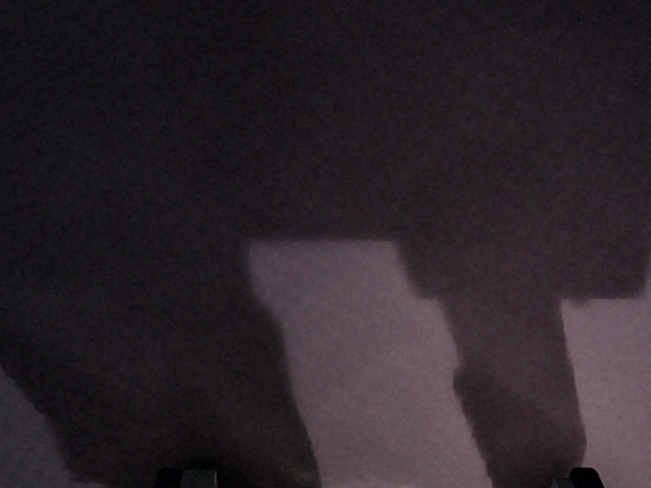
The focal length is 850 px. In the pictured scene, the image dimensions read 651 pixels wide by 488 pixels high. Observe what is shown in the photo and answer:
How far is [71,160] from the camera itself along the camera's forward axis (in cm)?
8.9

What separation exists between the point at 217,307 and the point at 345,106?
0.093ft

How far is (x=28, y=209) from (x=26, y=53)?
1.7 centimetres

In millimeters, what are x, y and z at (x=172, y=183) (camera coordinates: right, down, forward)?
(-16, -6, 91)

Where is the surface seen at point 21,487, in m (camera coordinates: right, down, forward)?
(-0.040, 0.032, 0.112)

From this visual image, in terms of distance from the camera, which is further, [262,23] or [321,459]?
[321,459]

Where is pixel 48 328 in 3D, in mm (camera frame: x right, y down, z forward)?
(-32, 10, 100)

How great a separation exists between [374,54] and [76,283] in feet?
0.139

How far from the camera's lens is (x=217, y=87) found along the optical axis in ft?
0.280

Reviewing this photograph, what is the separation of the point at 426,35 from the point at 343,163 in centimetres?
1.6

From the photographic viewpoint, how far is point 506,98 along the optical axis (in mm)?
86

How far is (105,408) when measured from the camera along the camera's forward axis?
0.347 ft

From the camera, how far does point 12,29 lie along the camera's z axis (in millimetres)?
83

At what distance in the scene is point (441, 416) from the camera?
106 mm

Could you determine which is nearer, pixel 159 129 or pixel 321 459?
pixel 159 129

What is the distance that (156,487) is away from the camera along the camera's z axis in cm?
10.3

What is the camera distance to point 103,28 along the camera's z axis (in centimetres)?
8.3

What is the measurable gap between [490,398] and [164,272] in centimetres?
4.2

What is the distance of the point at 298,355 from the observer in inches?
3.99

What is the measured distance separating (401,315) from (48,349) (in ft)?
0.138
